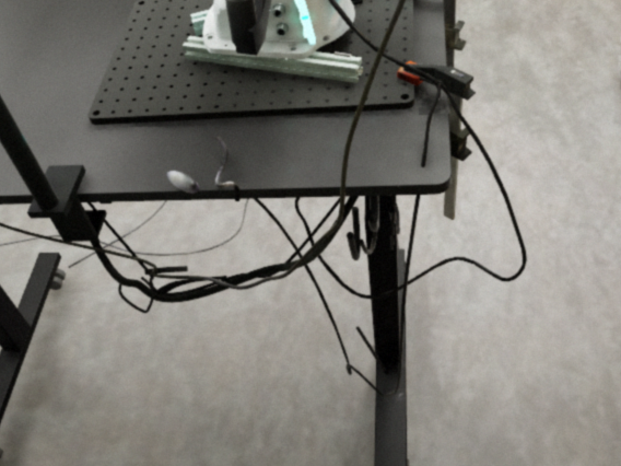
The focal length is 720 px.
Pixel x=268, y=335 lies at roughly 1.89 metres from the camera.
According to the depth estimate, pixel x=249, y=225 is 2.14 metres from the camera.
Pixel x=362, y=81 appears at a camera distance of 0.98 metres.
